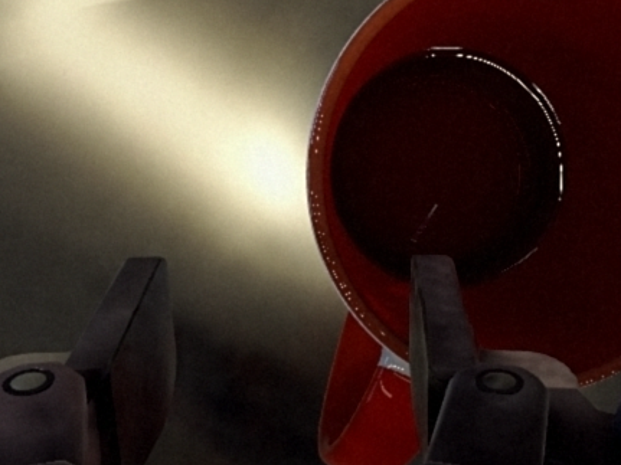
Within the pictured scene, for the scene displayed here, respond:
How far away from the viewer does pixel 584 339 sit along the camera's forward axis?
0.637ft

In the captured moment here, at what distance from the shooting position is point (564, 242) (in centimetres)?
24.3

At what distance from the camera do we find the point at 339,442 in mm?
203

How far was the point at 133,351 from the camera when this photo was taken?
125 millimetres

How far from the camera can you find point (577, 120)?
242mm

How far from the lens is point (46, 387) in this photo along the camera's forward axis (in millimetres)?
104

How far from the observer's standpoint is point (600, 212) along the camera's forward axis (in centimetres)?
23.0

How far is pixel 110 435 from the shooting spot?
117mm

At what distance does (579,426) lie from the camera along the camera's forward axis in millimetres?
104
